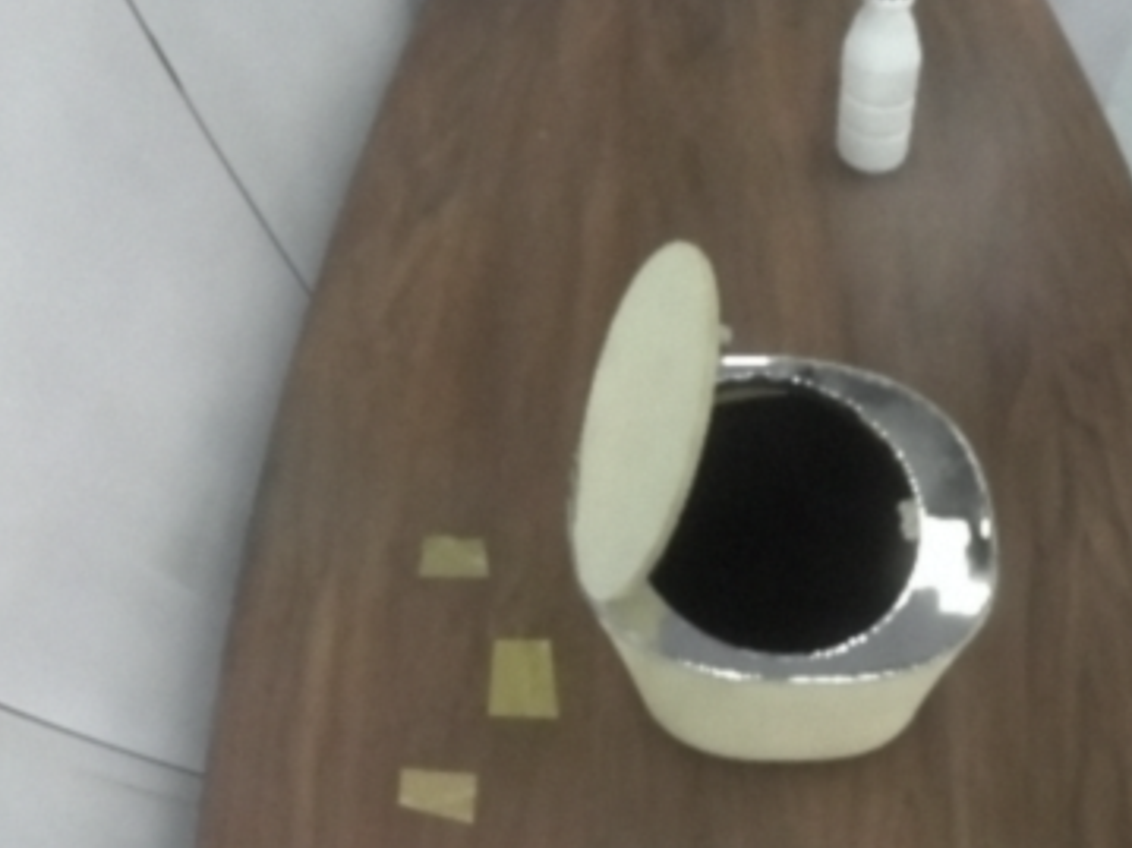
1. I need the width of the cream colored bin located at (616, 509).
14.1 centimetres.
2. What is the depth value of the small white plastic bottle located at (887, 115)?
50.5 centimetres.
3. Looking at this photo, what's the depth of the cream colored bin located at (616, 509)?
22.5 centimetres.
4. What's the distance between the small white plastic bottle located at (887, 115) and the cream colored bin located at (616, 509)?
39.7 centimetres.
